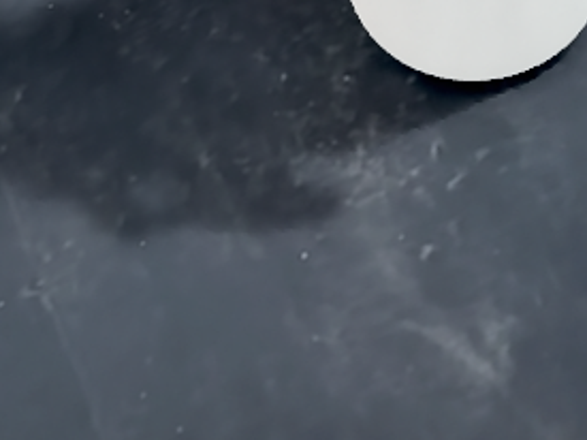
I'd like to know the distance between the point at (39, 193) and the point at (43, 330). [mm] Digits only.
57

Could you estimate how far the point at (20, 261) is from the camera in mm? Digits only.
587

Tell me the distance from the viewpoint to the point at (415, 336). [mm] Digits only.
557

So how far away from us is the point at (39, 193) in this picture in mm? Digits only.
596

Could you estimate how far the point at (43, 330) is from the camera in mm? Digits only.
576

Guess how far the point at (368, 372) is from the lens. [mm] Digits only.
555

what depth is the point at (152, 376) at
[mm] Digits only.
565

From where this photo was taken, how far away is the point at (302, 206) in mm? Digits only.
580

